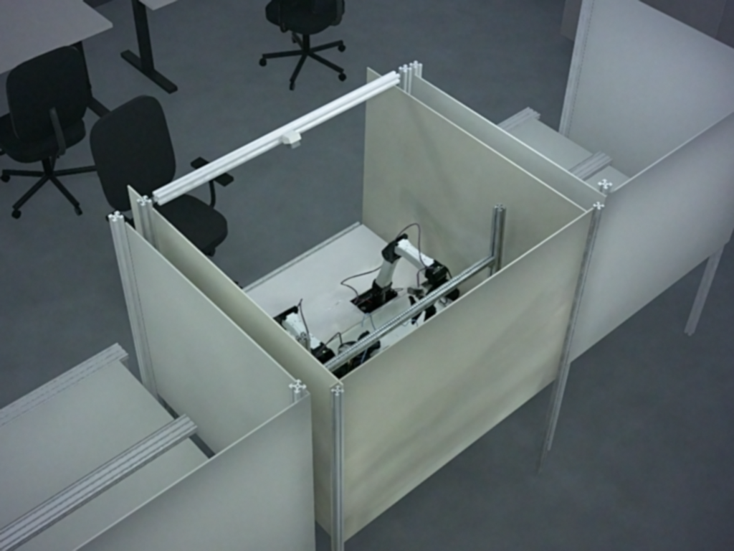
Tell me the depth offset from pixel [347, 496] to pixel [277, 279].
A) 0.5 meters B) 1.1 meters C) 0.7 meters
B) 1.1 meters
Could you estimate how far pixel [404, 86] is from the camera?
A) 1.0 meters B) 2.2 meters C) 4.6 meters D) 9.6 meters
C) 4.6 meters
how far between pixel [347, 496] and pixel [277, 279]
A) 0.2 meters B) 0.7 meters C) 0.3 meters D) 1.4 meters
D) 1.4 meters
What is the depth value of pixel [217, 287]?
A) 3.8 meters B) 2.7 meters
A) 3.8 meters
